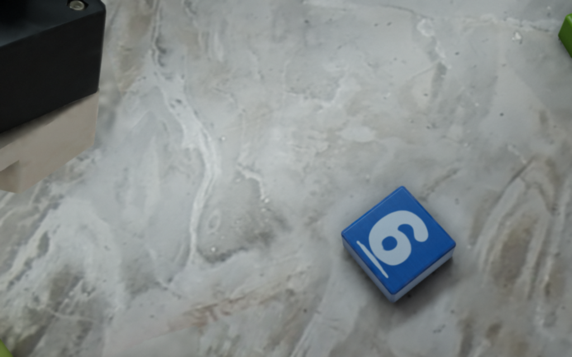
Input: Between the spot at pixel (102, 129) and the blue square block at (396, 250), which is at greater depth?
Output: The spot at pixel (102, 129).
Input: What's the z-distance of the spot at pixel (399, 99) from the camera?
Output: Approximately 266 millimeters.
Input: How far into the scene is the spot at pixel (423, 136), counting from the camera?
Output: Approximately 259 millimeters.
